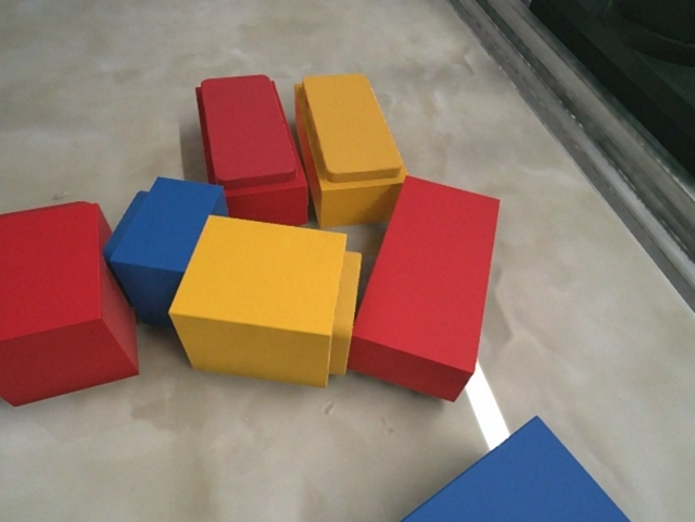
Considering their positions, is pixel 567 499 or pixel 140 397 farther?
pixel 140 397

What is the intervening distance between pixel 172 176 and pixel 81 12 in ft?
0.48

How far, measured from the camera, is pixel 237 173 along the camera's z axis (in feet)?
0.49

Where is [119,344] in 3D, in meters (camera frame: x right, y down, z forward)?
(-0.058, 0.021, 0.117)

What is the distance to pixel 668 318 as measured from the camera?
156 millimetres

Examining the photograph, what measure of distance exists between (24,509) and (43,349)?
3.8 centimetres

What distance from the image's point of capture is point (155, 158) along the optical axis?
186 mm

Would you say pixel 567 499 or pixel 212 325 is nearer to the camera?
pixel 567 499

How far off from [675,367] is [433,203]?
0.300 ft

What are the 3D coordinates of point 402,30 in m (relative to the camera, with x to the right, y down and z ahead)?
(0.032, -0.132, 0.266)

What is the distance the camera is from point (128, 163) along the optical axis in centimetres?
18.3

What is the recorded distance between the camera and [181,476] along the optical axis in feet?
0.38

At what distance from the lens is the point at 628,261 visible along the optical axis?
17.1cm

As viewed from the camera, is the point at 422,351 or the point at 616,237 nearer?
the point at 422,351

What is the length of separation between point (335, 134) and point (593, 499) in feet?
0.42

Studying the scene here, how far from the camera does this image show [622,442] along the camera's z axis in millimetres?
129

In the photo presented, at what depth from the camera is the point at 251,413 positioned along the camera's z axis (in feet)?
0.42
